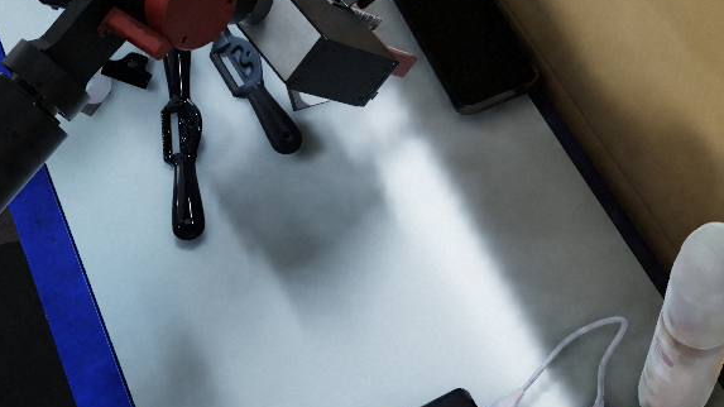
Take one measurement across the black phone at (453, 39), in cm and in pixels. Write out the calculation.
True span ≈ 7.7 cm
Edges: (424, 57), (501, 12)
Span in the image = √((501 - 424)² + (57 - 12)²) = 89 px
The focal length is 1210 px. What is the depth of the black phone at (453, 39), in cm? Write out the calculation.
Depth = focal length × true span / span in the image = 1210 × 7.7 / 89 = 104.7 cm
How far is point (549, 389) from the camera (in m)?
0.85
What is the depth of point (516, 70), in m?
0.98
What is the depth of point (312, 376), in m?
0.88
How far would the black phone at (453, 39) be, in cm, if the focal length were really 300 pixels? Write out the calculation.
Depth = focal length × true span / span in the image = 300 × 7.7 / 89 = 26.0 cm
